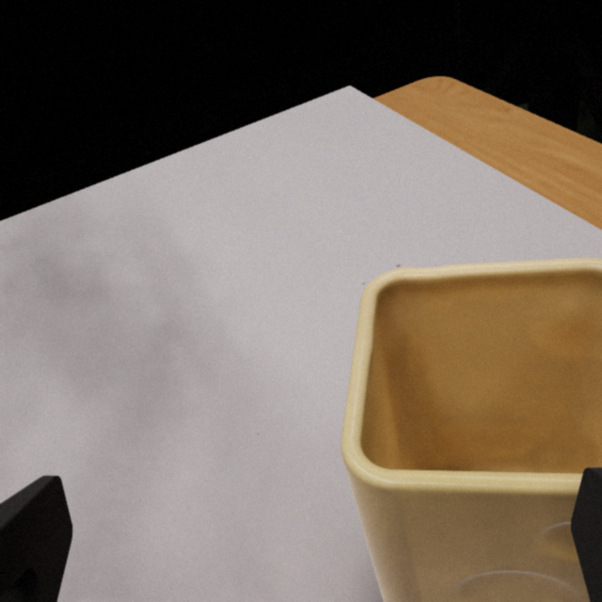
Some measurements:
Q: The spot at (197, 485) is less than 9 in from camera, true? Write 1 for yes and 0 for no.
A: 0
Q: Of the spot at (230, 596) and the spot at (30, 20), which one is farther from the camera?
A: spot at (30, 20)
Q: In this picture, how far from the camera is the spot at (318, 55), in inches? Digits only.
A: 59.5
